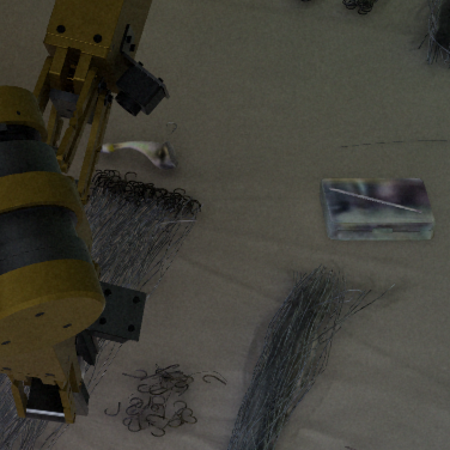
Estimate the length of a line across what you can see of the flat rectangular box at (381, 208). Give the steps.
Physical size ≈ 7.7 cm
Edge pixels: (321, 208), (431, 208)
Size in the image = 431 - 321 = 110 px
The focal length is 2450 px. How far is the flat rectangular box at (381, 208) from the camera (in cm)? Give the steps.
Distance = focal length * physical size / size in the image = 2450 * 7.7 / 110 = 171.5 cm
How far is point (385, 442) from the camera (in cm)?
151.9
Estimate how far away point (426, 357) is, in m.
1.60
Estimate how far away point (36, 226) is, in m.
1.04
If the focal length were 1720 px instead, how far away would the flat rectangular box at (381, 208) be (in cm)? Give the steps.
Distance = focal length * physical size / size in the image = 1720 * 7.7 / 110 = 120.4 cm
